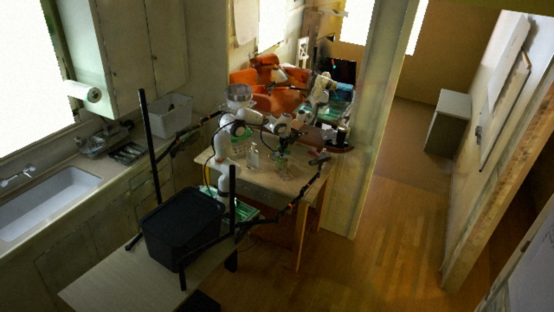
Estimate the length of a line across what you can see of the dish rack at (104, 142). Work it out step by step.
Physical span ≈ 39.8 cm
Edges: (81, 147), (122, 122)
Span in pixels = √((122 - 81)² + (147 - 122)²) = 48 px
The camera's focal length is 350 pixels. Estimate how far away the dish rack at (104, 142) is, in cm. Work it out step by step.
Distance = focal length · physical span / span in pixels = 350 · 39.8 / 48 = 290.2 cm
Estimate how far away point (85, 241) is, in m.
2.58
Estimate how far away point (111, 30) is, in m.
2.45
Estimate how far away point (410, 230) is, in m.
3.67
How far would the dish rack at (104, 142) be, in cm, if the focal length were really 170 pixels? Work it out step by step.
Distance = focal length · physical span / span in pixels = 170 · 39.8 / 48 = 141.0 cm
